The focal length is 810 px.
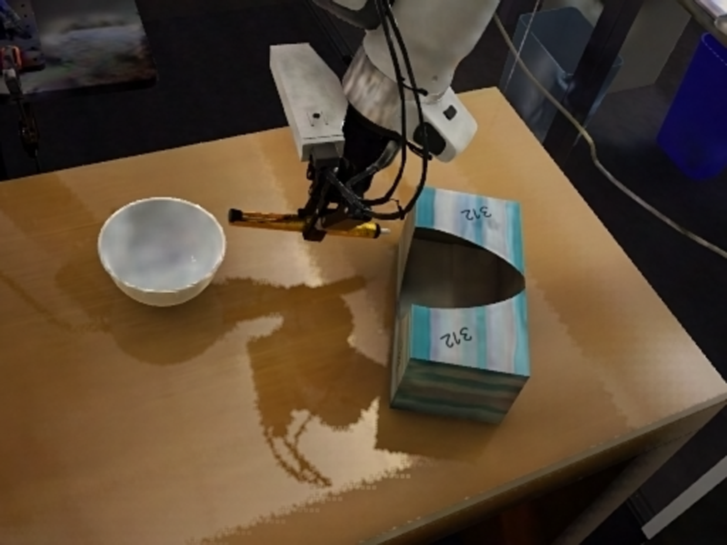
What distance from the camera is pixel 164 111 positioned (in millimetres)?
2193

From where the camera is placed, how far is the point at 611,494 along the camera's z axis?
3.492 feet

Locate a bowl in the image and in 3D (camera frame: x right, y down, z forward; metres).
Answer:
[148,254], at (-0.234, -0.019, 0.884)

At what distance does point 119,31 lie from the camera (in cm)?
123.4

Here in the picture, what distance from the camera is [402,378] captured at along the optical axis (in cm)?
78.4

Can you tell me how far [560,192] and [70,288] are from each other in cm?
61.8

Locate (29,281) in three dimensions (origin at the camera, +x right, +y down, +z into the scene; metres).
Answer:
(-0.352, 0.010, 0.857)

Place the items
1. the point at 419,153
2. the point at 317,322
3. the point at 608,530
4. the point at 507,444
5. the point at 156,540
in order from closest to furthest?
the point at 419,153 < the point at 156,540 < the point at 507,444 < the point at 317,322 < the point at 608,530

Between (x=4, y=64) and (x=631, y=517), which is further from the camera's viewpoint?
(x=631, y=517)

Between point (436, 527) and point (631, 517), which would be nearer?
point (436, 527)

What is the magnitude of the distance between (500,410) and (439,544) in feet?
2.812

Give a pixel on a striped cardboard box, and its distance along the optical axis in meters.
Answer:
(489, 365), 0.765 meters

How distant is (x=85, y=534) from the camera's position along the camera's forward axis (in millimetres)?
710

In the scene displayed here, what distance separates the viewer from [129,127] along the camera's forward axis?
2.138 m

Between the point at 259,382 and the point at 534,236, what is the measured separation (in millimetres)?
401

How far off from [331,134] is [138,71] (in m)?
0.610

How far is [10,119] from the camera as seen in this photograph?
208.7 cm

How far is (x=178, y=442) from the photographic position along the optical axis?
30.50 inches

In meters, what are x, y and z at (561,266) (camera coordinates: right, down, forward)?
(0.241, -0.008, 0.990)

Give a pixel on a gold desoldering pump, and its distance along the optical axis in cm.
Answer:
[297,220], 85.8 cm
